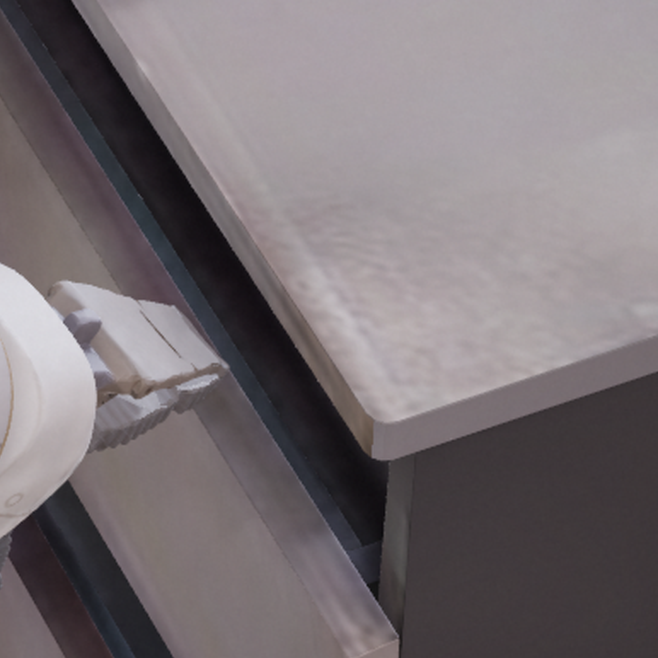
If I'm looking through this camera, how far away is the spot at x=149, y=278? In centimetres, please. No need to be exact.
Somewhere near 157 cm.
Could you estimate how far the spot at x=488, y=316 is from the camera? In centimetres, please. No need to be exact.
It's roughly 141 cm from the lens.
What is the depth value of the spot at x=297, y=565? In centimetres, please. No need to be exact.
That's 148 cm.
